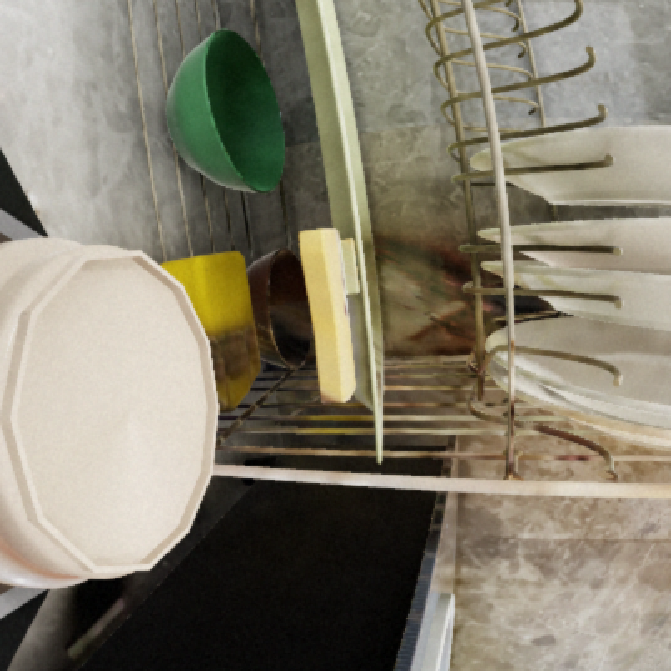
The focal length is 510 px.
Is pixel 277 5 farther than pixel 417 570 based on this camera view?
Yes

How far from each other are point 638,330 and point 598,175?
0.648 ft

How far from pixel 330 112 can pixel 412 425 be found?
0.978ft

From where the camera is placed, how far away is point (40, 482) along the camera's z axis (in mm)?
79

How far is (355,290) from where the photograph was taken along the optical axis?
0.641 feet

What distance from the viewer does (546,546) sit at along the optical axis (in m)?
0.420

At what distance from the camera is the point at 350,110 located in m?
0.377

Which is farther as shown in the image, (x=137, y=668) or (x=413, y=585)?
(x=413, y=585)

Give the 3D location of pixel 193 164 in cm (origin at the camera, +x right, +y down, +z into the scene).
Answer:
(-8.6, -11.2, 30.7)

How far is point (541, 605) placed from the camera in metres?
0.432

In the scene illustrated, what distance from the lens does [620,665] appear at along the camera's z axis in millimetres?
417

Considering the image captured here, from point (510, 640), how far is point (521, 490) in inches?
14.99

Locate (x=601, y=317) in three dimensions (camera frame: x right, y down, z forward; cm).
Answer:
(12.8, -1.3, 22.3)

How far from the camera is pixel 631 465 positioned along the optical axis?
0.386 metres

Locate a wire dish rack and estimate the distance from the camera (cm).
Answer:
(513, 478), 19.3 cm

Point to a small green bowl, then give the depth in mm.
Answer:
(240,152), 367 mm

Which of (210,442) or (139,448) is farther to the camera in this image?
(210,442)

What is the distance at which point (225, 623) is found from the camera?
0.188 m

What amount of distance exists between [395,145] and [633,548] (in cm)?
41.3
